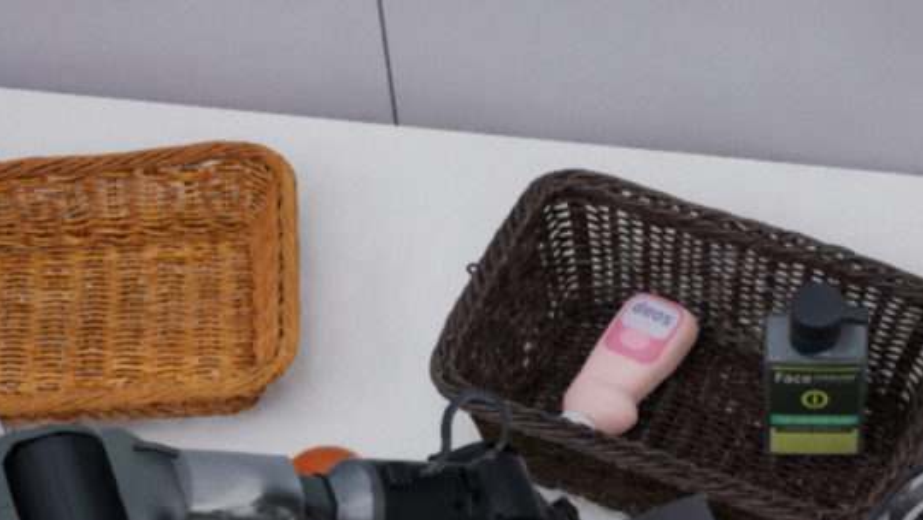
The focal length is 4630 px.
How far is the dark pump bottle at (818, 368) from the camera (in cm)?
272.4
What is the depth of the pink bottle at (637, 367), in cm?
281.6
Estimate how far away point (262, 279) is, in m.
2.910
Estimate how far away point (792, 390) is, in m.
2.752
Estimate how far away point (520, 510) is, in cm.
252.4
